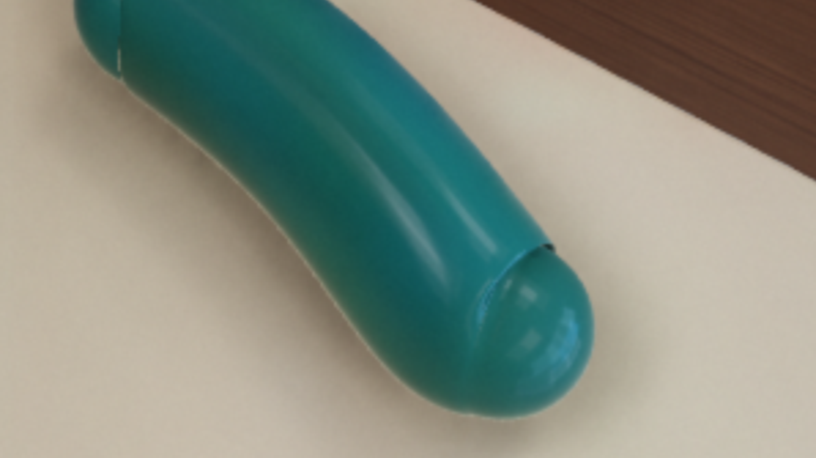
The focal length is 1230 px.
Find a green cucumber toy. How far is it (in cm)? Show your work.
Position in the image: (272, 102)
Edge pixels: (275, 224), (421, 85)
Apparent span = √((421 − 275)² + (224 − 85)²) = 202 px
True span ≈ 2.1 cm
Distance = focal length × true span ÷ apparent span = 1230 × 2.1 ÷ 202 = 12.8 cm
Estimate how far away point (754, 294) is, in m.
0.14
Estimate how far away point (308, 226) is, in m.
0.12
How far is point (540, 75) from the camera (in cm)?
15.3
